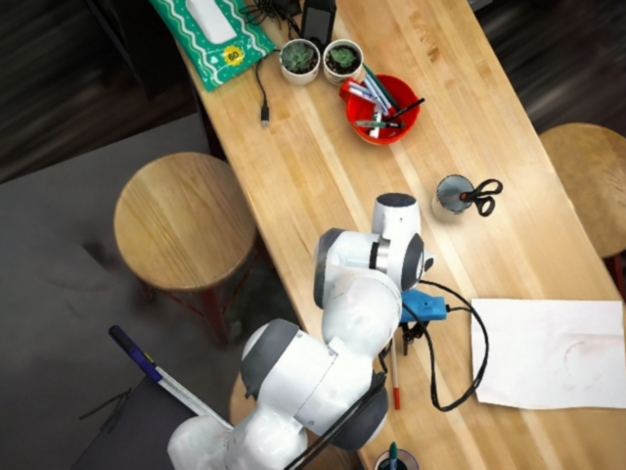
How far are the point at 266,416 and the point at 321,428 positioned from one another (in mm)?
77

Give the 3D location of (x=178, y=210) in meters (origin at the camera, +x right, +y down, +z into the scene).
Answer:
(-0.310, -0.058, 2.451)

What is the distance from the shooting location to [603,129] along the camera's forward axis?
2.52 m

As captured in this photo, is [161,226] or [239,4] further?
[161,226]

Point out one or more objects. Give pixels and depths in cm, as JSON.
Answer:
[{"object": "white plant pot", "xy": [349, 55], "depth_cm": 216.2}, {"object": "white paper sheet", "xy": [547, 343], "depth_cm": 206.3}, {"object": "wooden stool", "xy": [166, 223], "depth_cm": 244.2}, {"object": "black scissors", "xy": [465, 199], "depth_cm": 202.8}]

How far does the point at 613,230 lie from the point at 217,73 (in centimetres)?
98.4

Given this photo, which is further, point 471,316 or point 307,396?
point 471,316

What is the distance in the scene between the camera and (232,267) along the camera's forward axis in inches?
95.15

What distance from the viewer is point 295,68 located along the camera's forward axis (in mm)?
2145

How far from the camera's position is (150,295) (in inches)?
118.00

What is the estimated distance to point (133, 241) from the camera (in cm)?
243.1

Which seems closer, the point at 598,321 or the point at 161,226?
the point at 598,321

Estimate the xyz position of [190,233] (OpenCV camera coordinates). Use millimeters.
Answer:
(-282, -3, 2437)

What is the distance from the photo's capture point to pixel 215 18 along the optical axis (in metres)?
2.19

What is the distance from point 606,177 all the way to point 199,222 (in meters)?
0.95

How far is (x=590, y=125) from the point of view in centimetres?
252.4

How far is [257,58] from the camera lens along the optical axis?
219.2 cm

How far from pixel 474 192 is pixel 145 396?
2.449 feet
